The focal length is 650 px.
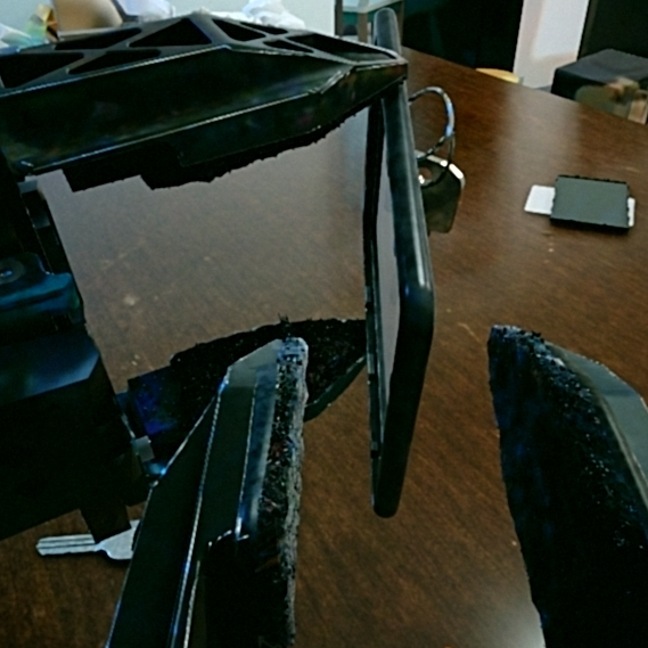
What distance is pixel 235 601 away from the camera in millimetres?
79

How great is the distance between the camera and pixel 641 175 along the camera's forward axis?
0.629m

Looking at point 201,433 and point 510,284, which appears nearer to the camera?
point 201,433

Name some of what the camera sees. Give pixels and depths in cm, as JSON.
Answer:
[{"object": "white card", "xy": [542, 196], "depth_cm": 58.9}, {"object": "black framed card holder", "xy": [396, 309], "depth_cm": 13.6}, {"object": "dark rectangular slab", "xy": [597, 210], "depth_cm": 56.0}]

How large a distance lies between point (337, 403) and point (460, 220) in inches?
9.99

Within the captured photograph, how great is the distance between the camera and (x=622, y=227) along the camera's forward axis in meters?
0.531

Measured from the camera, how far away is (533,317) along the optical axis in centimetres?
43.9

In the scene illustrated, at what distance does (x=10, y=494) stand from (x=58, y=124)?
63mm

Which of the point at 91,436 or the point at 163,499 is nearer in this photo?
the point at 163,499

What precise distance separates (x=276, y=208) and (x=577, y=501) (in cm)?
52.2

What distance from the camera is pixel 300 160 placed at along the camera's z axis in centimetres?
67.5

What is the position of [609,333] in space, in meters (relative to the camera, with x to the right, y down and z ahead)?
(0.184, 0.006, 0.424)

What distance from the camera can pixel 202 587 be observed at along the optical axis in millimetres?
70

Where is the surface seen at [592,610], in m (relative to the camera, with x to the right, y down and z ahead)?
(0.031, 0.033, 0.076)

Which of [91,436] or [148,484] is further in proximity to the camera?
[148,484]

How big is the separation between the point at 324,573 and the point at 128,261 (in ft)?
1.032

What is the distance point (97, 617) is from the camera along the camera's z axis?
26.7cm

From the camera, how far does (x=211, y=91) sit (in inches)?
4.22
